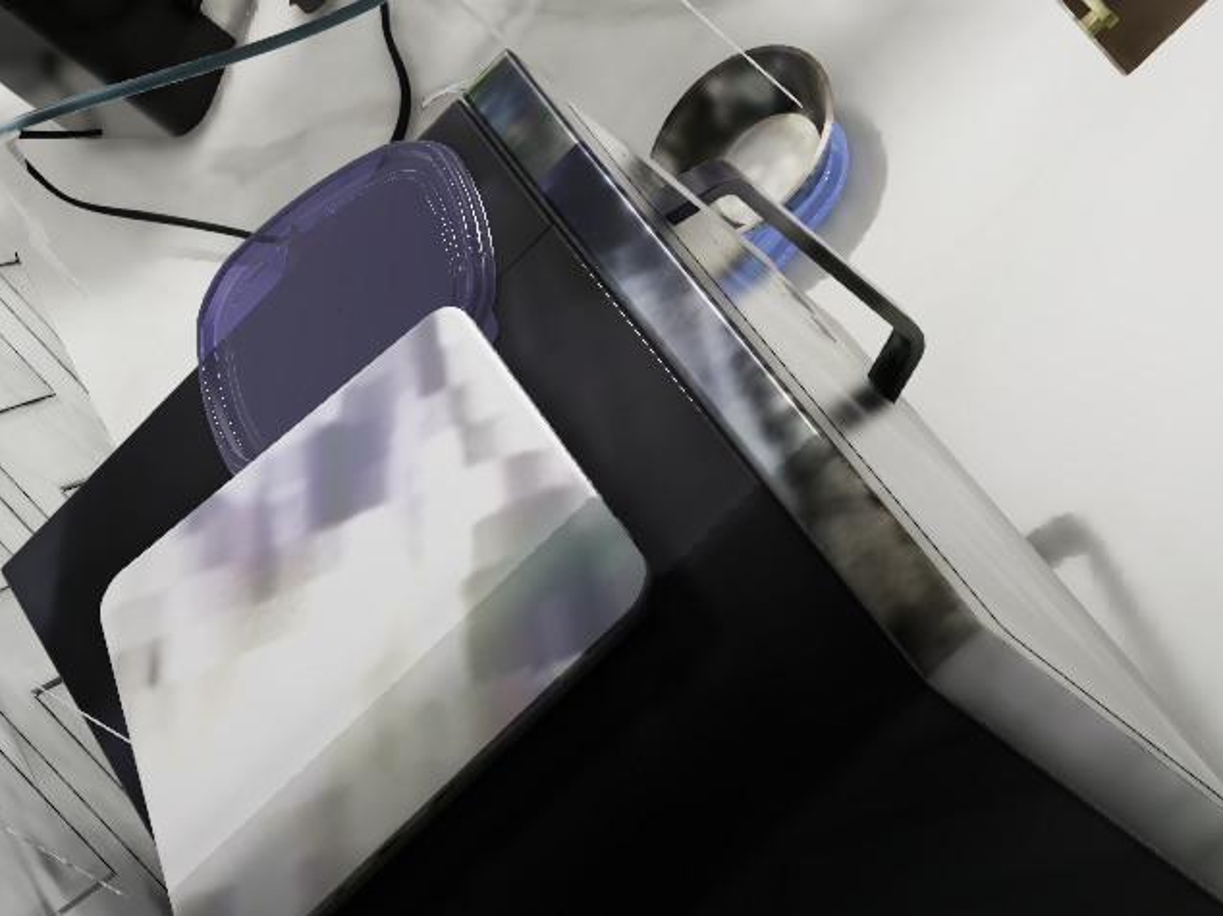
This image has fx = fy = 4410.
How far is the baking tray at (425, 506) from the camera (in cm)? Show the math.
True span ≈ 26.9 cm
Edges: (148, 811), (573, 457)
Span in the image = √((573 − 148)² + (811 − 457)²) = 553 px
Depth = focal length × true span / span in the image = 4410 × 26.9 / 553 = 214.5 cm
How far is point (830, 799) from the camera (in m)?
1.893
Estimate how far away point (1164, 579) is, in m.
2.252
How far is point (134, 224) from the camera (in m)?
2.919
